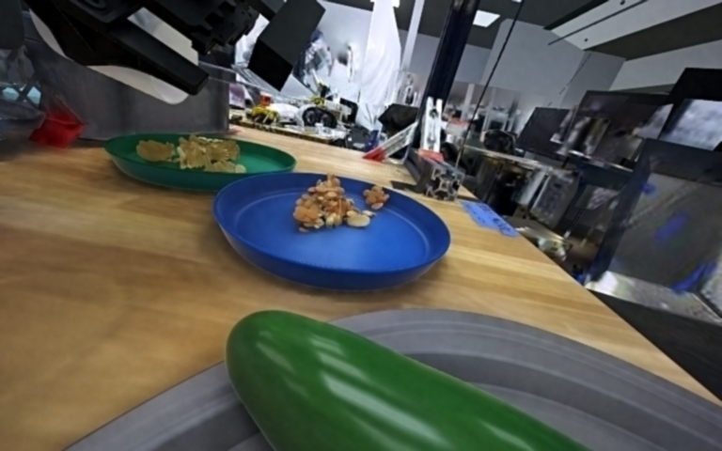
Query: Give me the depth of the surface at (600, 414).
a) 10 cm
b) 45 cm
c) 5 cm
d) 21 cm
Result: a
Query: Which object has the greater depth, the surface at (266, 200) or the surface at (717, 418)?
a) the surface at (717, 418)
b) the surface at (266, 200)
Result: b
Query: What is the depth value of the surface at (337, 401)?
a) 19 cm
b) 10 cm
c) 5 cm
d) 3 cm
Result: c
Query: Quick one: depth of the surface at (200, 441)?
a) 7 cm
b) 11 cm
Result: a
Query: Is the surface at (635, 442) nearer to the camera than the surface at (276, 225), or the other way round?
a) the surface at (635, 442)
b) the surface at (276, 225)
Result: a
Query: What's the spatial distance between the surface at (200, 441) and the surface at (266, 200)?
a) 62 cm
b) 35 cm
c) 19 cm
Result: c
Query: Straight-line distance, the surface at (717, 418) to the surface at (600, 414)?
a) 5 cm
b) 17 cm
c) 31 cm
d) 9 cm
Result: a
